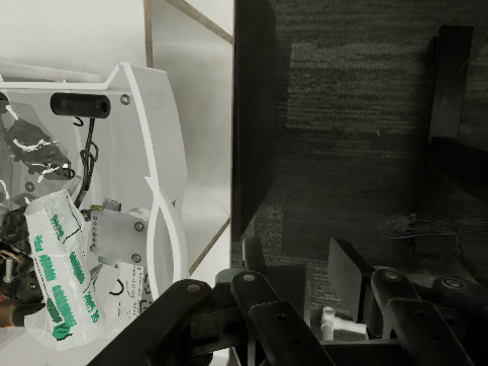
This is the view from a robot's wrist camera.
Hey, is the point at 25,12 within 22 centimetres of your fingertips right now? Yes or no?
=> no
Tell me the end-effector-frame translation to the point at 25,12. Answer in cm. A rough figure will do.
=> 20 centimetres left / 14 centimetres up / 19 centimetres forward
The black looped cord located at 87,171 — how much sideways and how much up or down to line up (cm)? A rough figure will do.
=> 11 centimetres left / 3 centimetres up
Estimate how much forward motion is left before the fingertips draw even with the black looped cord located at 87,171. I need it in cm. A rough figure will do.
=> 4 centimetres
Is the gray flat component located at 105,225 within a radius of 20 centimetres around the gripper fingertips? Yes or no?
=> yes
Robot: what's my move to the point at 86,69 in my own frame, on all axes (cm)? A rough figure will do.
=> 15 centimetres left / 10 centimetres up / 18 centimetres forward
